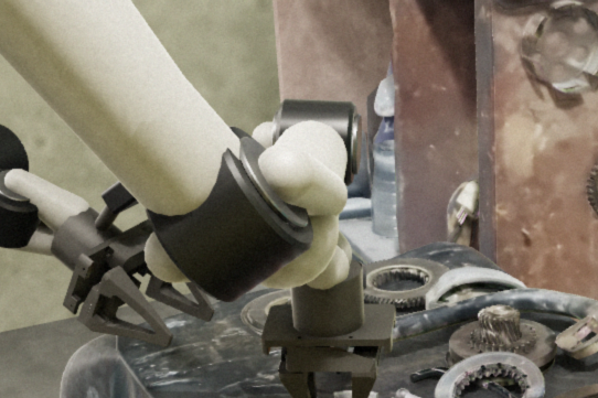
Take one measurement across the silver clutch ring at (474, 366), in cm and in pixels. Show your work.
Physical size ≈ 9.6 cm
Opposite edges: (434, 390), (545, 390)
Size in pixels = 545 − 434 = 111 px
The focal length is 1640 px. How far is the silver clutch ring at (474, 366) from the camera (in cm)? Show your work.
Distance from the camera = focal length × physical size ÷ size in pixels = 1640 × 9.6 ÷ 111 = 141.8 cm
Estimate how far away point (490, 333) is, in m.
1.47
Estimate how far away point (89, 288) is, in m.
1.47
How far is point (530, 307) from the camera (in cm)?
154.7
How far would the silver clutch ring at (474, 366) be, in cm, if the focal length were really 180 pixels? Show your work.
Distance from the camera = focal length × physical size ÷ size in pixels = 180 × 9.6 ÷ 111 = 15.6 cm
